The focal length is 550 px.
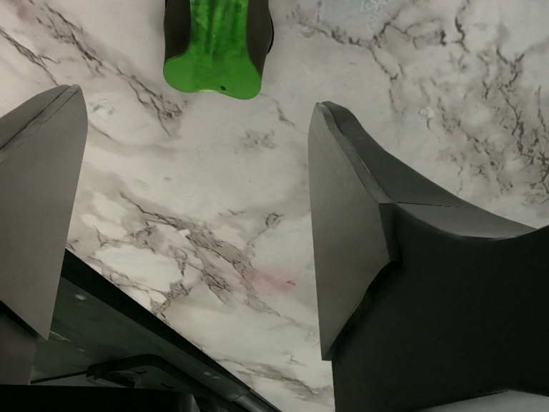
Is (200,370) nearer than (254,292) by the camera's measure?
No

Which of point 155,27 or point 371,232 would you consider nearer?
point 371,232

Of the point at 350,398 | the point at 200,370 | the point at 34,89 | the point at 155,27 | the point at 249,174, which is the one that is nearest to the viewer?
the point at 350,398

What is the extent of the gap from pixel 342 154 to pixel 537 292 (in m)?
0.067

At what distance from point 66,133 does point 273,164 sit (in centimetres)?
14.3

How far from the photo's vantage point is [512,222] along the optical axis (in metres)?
0.079

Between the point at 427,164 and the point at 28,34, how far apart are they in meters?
0.181

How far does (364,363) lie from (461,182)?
192 mm

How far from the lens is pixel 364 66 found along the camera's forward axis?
219 mm

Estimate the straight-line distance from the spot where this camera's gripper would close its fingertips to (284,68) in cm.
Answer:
9.0

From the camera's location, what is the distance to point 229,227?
30.7 cm

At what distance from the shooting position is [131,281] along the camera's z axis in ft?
1.164

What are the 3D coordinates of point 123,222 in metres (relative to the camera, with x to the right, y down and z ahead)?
(-0.083, 0.009, 0.303)

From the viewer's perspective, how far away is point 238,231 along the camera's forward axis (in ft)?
1.016

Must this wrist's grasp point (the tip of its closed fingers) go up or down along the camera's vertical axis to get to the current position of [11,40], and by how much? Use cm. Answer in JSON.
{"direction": "up", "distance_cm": 3.4}

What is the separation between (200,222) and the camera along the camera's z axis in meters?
0.303

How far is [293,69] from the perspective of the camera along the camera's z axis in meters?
0.220

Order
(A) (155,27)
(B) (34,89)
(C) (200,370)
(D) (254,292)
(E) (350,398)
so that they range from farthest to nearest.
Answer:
(C) (200,370) > (D) (254,292) > (B) (34,89) > (A) (155,27) > (E) (350,398)

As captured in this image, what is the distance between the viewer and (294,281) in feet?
1.160

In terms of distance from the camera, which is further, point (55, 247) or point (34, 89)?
point (34, 89)

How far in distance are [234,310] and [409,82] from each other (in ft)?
0.717

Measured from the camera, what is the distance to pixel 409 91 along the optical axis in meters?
0.229

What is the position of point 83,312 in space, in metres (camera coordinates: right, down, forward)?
(-0.133, 0.075, 0.386)

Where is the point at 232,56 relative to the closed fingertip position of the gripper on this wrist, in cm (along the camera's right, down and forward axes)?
(0.4, -2.3, 5.3)

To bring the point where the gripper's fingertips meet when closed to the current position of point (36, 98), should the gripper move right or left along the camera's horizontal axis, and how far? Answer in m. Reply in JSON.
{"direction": "left", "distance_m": 0.036}

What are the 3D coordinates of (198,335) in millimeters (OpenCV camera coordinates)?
(-58, 99, 420)

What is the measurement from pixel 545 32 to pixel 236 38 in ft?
0.381
